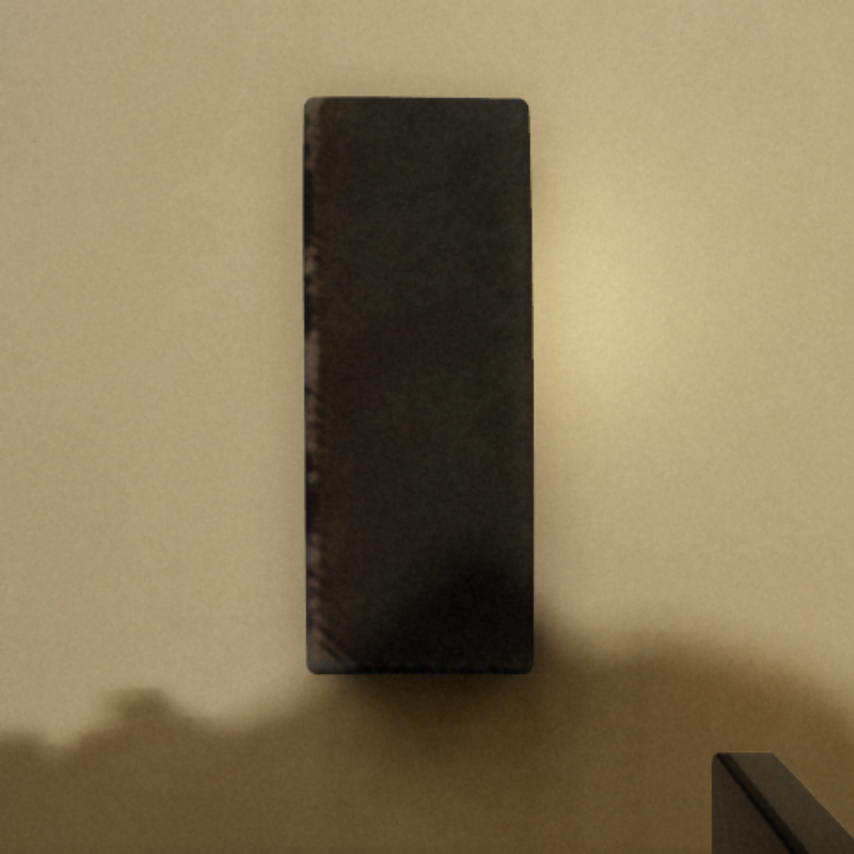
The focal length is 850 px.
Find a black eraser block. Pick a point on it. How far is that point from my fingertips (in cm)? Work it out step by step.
Where the fingertips would meet: pixel (349, 791), depth ~ 11.0 cm
Black eraser block: pixel (452, 262), depth ~ 18.2 cm
Ahead = object depth - fingertip depth = 18.2 - 11.0 = 7.2 cm
Right of the fingertips ~ 1.4 cm
Down from the fingertips ~ -8.2 cm
Total distance = sqrt(ahead**2 + right**2 + down**2) = sqrt(7.2**2 + 1.4**2 + (-8.2)**2) = 11.0 cm
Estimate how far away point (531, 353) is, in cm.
18.2
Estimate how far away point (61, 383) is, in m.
0.213
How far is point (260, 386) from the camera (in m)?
0.211
